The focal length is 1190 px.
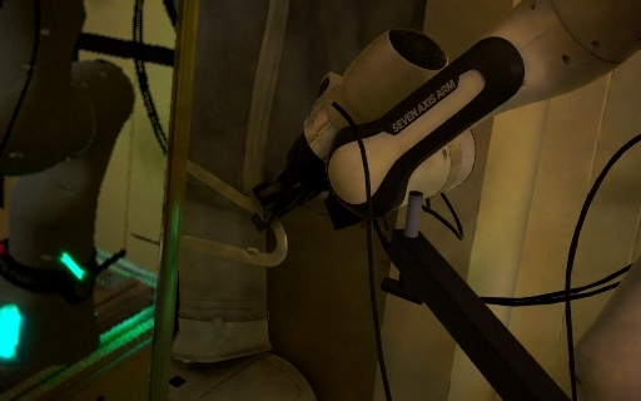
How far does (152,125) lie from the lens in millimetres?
1015

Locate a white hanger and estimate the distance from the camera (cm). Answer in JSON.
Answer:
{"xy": [243, 255], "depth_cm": 154.9}

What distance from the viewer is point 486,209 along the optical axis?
1631 millimetres

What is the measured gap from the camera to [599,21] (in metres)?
1.07

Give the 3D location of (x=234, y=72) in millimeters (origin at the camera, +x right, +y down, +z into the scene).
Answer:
(-123, -184, 1712)

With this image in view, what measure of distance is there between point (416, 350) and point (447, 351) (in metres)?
0.05

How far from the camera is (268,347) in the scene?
2080 millimetres

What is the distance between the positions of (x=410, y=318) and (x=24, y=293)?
0.87m

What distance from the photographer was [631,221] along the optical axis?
1.71 metres

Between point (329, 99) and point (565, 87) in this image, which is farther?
point (329, 99)

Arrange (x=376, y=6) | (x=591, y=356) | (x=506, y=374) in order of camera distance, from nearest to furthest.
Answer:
(x=506, y=374)
(x=591, y=356)
(x=376, y=6)

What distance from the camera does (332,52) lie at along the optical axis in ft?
5.40

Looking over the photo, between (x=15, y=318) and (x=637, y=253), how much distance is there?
3.424ft

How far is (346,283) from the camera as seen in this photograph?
6.633 ft

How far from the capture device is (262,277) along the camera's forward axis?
2019 millimetres

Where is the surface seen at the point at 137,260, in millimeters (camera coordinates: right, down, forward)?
(-163, 53, 1058)

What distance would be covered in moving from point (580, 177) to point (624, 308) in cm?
67.8

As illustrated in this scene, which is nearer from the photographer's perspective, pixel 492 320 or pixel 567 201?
pixel 492 320
